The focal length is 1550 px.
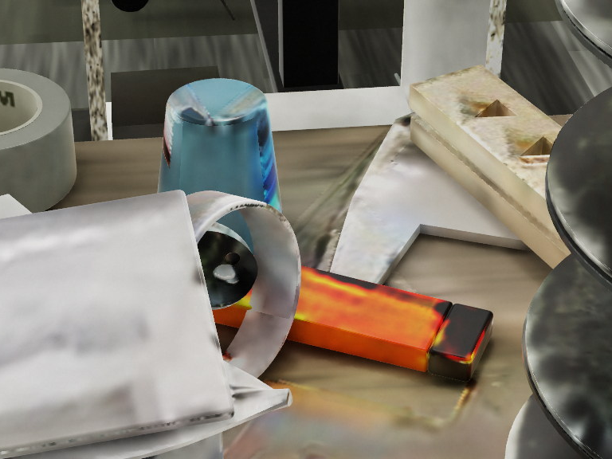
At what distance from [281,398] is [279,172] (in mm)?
347

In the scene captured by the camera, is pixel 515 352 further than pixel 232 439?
Yes

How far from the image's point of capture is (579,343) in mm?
562

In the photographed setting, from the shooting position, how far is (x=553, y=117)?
1003 millimetres

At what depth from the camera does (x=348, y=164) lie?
37.40 inches

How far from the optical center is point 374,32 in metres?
2.778

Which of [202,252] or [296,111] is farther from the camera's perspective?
[296,111]

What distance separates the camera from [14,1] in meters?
2.882

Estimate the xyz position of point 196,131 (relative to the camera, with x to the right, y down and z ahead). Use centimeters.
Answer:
(-5.8, -5.1, 81.8)

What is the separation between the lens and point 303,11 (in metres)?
2.268

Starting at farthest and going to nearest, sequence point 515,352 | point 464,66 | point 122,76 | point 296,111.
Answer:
point 296,111 → point 122,76 → point 464,66 → point 515,352

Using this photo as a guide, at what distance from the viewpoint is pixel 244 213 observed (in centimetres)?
77.6

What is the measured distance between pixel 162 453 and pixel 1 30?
7.453ft

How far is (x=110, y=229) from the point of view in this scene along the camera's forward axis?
2.269ft

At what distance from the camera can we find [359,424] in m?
0.740

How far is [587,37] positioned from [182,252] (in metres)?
0.260

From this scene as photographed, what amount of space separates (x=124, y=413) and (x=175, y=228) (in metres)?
0.113

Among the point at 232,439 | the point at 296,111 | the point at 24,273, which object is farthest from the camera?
the point at 296,111

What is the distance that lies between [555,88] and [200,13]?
679mm

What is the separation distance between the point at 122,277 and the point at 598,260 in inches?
9.81

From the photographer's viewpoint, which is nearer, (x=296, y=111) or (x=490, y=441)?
(x=490, y=441)

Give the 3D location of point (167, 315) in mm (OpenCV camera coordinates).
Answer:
(-58, 36, 646)

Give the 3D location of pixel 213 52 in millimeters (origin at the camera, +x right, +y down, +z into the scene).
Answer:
(-162, -309, 2705)
